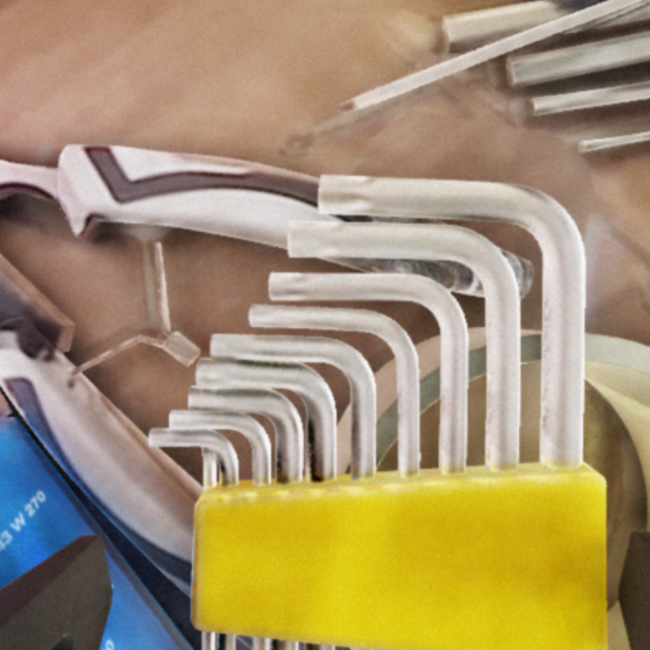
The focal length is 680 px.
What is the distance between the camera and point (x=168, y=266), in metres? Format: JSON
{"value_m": 0.167}

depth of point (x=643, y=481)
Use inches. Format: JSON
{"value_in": 6.6}

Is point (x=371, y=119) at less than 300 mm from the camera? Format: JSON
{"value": true}

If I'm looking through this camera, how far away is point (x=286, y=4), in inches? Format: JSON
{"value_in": 6.5}

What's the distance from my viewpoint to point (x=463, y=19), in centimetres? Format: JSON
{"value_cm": 15.5}

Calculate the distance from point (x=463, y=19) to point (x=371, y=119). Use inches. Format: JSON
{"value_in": 1.2}

